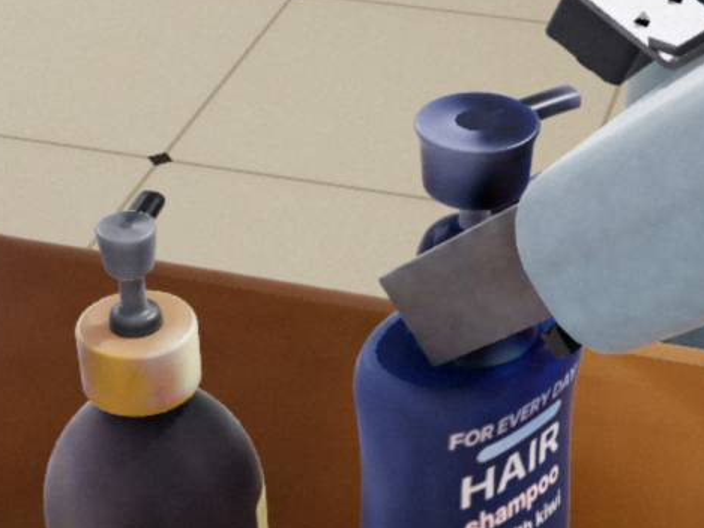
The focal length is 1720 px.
Where along the depth axis is the dark brown pump bottle at <191, 515>, counting from the camera?
(A) 1187 millimetres
(B) 808 millimetres
(C) 550 millimetres
(D) 1743 millimetres
C
Could you work out the distance between pixel <431, 188> and the dark brown pump bottle at <191, 515>?
(A) 149 millimetres
(B) 267 millimetres
(C) 83 millimetres
A
distance camera pixel <424, 491>
(A) 900 millimetres
(B) 497 millimetres
(C) 275 millimetres
(D) 1627 millimetres
B
Which is nearer in depth, pixel <550, 405> or pixel <694, 302>?
(A) pixel <694, 302>
(B) pixel <550, 405>
A
